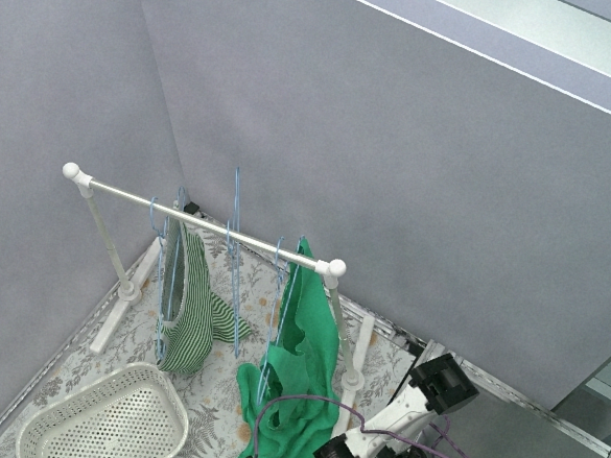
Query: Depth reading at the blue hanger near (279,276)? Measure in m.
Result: 1.31
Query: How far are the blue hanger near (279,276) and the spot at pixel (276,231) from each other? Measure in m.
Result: 0.49
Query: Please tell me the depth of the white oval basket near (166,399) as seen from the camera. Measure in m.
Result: 1.67
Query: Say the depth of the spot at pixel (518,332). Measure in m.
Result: 1.48
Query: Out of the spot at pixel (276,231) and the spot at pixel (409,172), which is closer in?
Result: spot at pixel (409,172)
